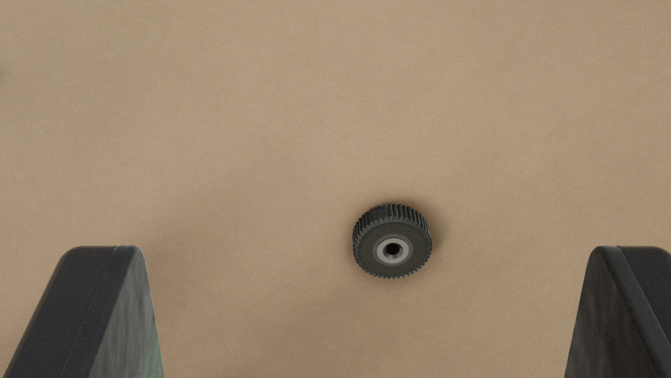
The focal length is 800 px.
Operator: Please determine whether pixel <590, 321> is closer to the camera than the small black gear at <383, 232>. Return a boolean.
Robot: True
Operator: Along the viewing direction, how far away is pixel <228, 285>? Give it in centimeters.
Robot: 22.3 centimeters.
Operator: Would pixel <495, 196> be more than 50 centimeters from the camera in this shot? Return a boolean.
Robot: False
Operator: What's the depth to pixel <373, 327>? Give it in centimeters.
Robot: Roughly 23.1 centimeters from the viewpoint.
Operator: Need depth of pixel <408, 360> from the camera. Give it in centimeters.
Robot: Its depth is about 23.8 centimeters.
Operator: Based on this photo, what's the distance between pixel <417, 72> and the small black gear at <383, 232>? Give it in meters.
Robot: Around 0.042 meters, point to point.
